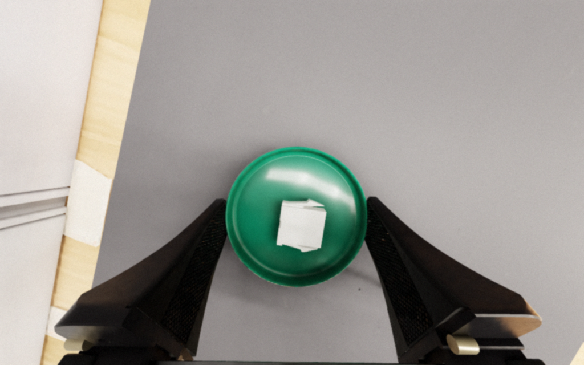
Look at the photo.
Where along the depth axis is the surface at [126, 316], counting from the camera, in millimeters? approx. 51 mm
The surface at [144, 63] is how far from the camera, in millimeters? approx. 135 mm
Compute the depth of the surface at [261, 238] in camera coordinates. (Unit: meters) approx. 0.121 m
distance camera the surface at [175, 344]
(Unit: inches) approx. 2.8 in
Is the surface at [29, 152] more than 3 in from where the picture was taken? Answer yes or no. yes
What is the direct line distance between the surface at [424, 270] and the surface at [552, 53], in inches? approx. 7.3 in
